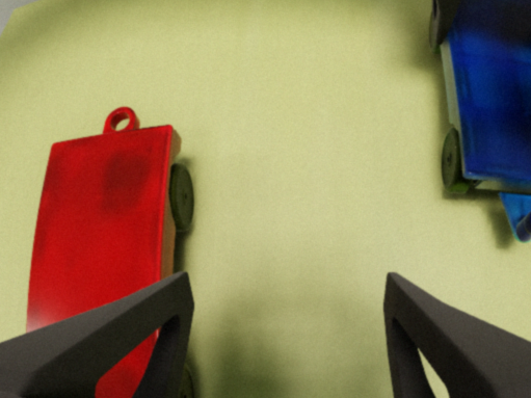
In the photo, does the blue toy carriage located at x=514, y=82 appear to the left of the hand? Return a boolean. False
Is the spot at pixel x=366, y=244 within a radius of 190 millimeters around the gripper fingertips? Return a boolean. True
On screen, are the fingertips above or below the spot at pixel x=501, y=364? Above.
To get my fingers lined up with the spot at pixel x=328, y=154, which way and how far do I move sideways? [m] Right 0.016 meters.
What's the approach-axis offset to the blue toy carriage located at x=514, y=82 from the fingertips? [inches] Roughly 4.2 inches.
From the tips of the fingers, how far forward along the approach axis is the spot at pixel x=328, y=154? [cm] Roughly 12.1 centimeters.
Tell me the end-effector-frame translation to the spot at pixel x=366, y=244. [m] Right 0.036 meters, down 0.032 meters, forward 0.082 meters.
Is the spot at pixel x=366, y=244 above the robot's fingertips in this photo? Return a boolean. True.
